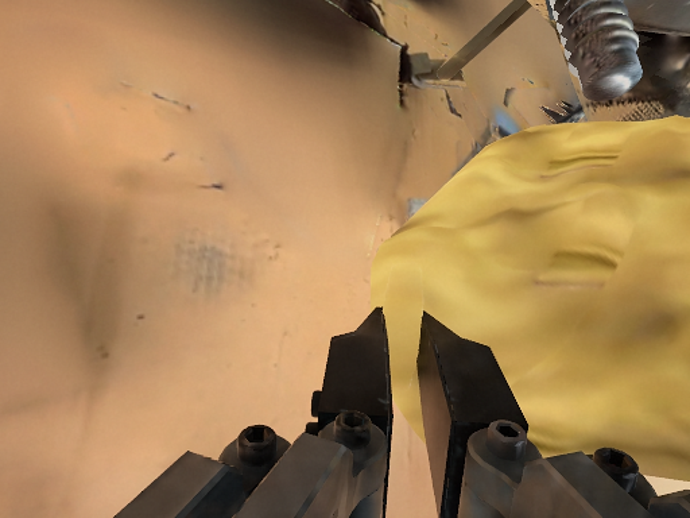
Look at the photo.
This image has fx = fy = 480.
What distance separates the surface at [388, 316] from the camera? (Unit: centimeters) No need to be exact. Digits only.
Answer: 12
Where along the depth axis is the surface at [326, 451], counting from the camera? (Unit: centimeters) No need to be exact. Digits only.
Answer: 5
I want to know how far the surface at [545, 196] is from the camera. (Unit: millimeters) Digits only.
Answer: 161
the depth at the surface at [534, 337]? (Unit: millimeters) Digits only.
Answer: 133
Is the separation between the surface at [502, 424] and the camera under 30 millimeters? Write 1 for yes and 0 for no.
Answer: 0
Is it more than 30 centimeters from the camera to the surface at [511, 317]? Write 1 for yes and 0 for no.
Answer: 0
